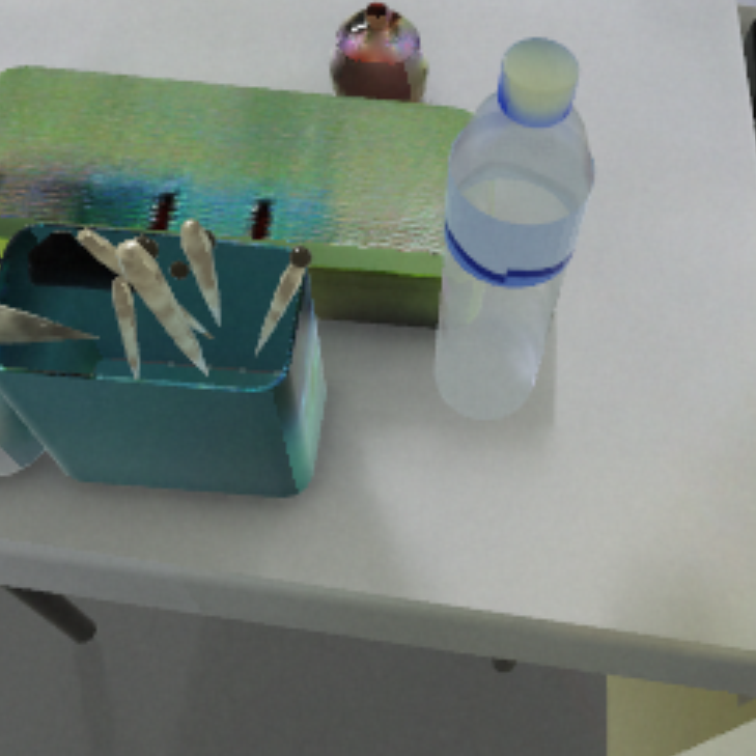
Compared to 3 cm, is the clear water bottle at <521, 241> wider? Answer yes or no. yes
